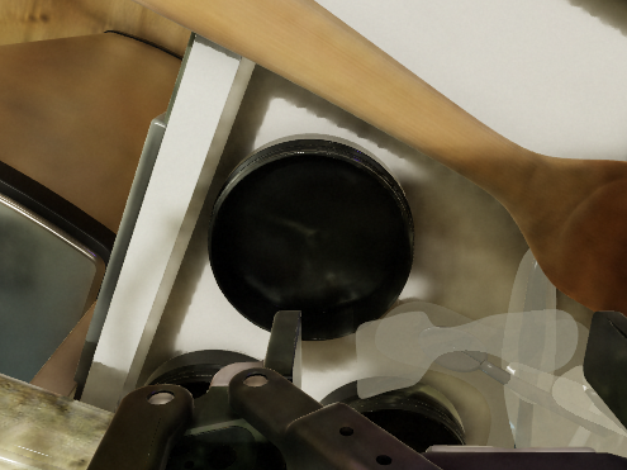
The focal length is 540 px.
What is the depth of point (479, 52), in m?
0.226
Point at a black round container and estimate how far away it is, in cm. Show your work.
Pixel: (295, 205)
Endpoints: (208, 236), (415, 236)
Size in the image = 415 - 208 = 207 px
Physical size ≈ 9.3 cm
Depth = focal length * physical size / size in the image = 540 * 9.3 / 207 = 24.3 cm
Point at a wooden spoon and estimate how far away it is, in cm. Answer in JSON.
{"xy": [590, 218], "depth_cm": 24.3}
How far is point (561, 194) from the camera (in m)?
0.218
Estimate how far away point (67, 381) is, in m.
0.265
